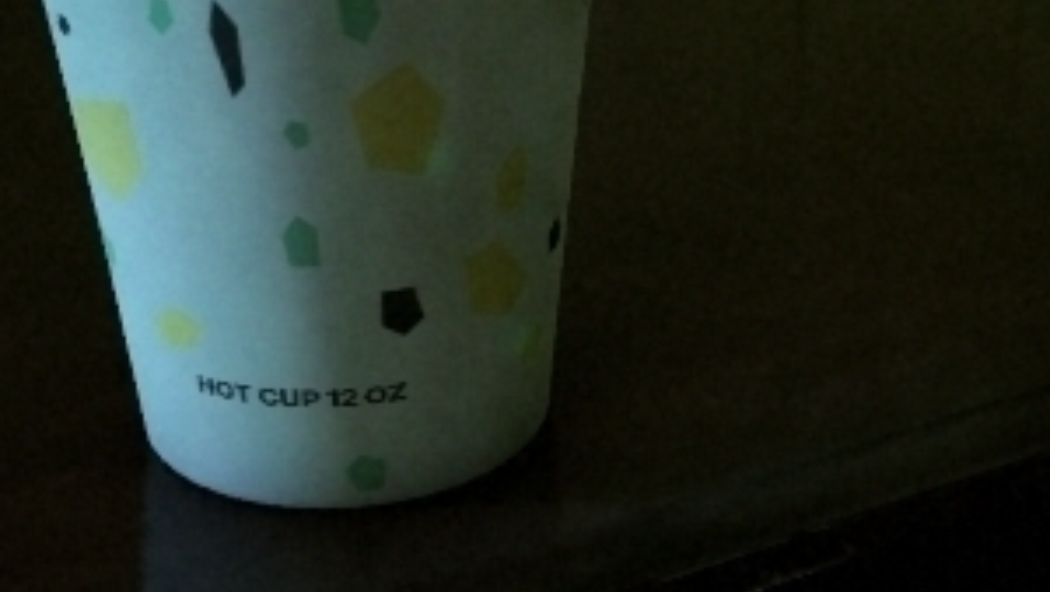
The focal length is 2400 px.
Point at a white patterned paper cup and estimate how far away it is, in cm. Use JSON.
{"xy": [397, 148], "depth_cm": 31.9}
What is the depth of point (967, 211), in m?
0.449
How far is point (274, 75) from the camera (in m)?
0.310
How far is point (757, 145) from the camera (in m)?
0.473
